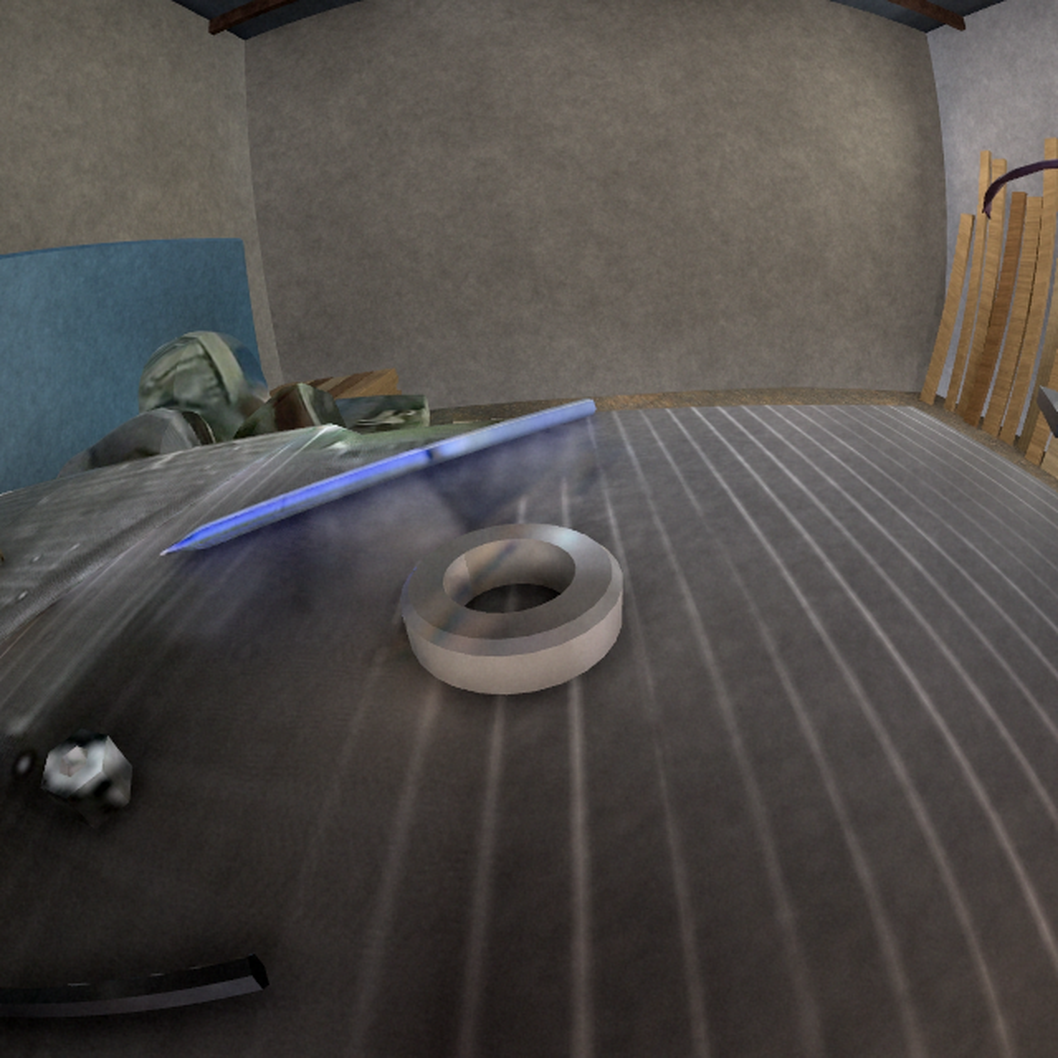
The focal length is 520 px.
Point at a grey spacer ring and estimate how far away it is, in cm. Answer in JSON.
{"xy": [509, 643], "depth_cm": 8.2}
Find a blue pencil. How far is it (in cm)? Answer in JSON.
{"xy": [204, 534], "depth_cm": 14.4}
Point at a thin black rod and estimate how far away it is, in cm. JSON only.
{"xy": [228, 974], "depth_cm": 3.7}
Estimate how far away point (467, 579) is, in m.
0.11
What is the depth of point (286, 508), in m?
0.16
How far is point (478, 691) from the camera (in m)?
0.09
